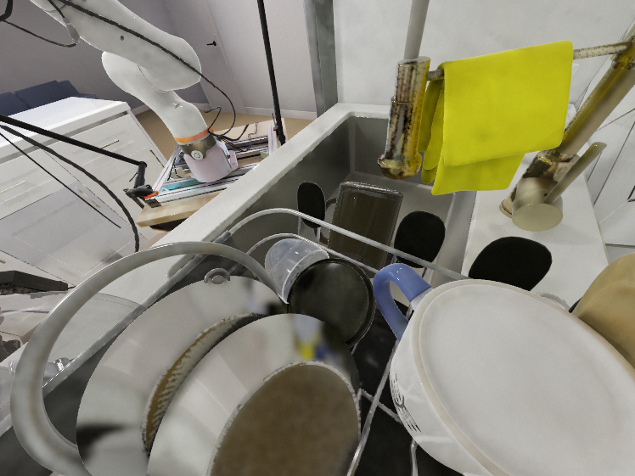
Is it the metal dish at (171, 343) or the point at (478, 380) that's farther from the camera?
The metal dish at (171, 343)
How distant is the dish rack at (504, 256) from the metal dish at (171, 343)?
8.5 inches
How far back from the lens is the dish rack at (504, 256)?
5.7 inches
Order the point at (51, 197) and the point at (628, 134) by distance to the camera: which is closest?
The point at (628, 134)
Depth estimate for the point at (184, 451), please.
3.8 inches
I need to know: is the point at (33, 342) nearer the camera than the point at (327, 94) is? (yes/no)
Yes
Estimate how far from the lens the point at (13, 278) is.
14.1 inches
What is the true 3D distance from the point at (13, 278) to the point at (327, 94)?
37.7 inches
